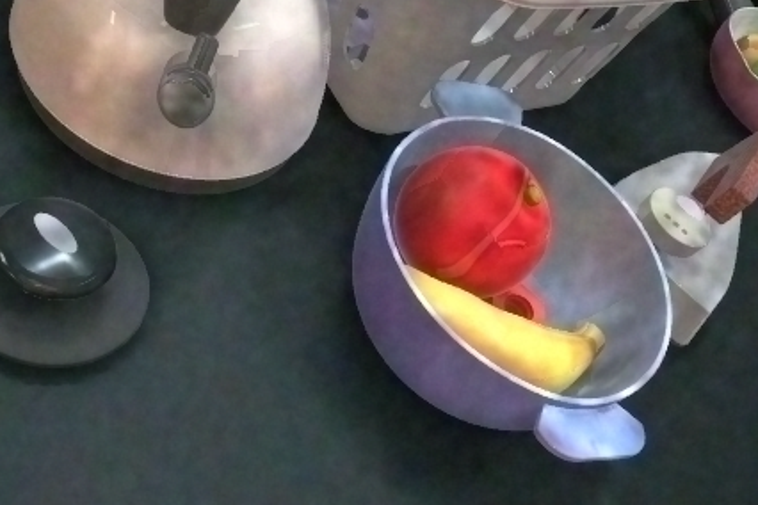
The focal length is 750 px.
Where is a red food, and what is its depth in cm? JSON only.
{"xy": [483, 223], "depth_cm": 25.6}
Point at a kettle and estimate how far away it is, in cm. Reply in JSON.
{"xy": [230, 16], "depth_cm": 24.4}
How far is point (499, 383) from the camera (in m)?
0.232
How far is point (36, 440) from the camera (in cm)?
22.5
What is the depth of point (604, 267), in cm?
30.5
